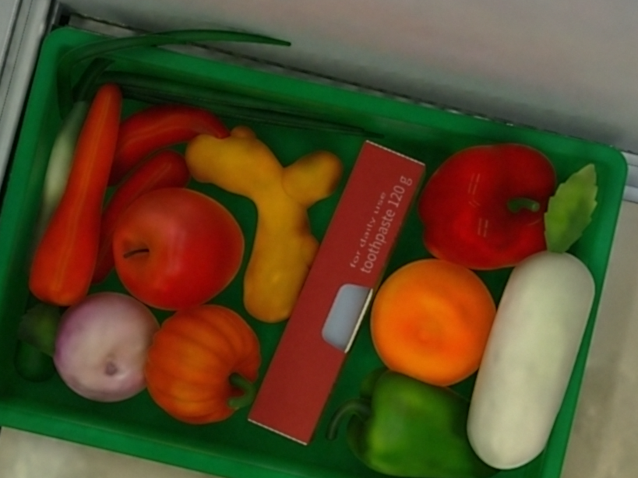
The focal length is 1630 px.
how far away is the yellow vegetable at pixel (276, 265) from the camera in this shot 1022 mm
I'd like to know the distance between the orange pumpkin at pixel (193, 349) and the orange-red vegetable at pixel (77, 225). 110 mm
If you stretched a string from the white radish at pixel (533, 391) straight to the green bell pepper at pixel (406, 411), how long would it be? 78 mm
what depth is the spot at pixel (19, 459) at 1059 mm
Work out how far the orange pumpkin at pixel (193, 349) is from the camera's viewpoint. 979 mm
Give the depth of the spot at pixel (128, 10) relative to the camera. 1066 mm
